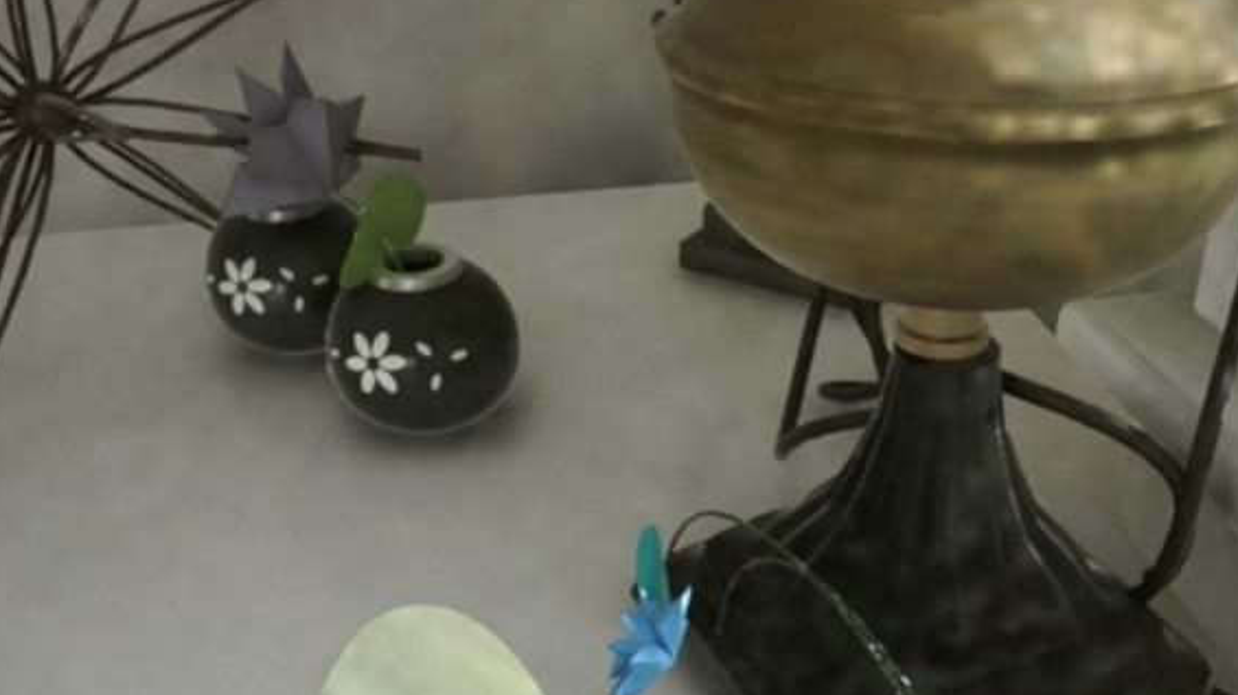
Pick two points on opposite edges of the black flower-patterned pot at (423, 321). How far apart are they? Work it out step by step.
Physical size ≈ 15.3 cm
Edge pixels: (234, 68), (475, 420)
Apparent size = √((475 − 234)² + (420 − 68)²) = 427 px
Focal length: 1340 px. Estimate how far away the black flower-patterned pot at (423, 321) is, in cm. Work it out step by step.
Depth = focal length × physical size / apparent size = 1340 × 15.3 / 427 = 48.0 cm
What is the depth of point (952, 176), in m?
0.24
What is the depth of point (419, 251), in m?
0.48
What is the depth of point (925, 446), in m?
0.33
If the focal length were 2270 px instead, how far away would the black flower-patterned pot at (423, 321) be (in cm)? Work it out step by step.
Depth = focal length × physical size / apparent size = 2270 × 15.3 / 427 = 81.3 cm
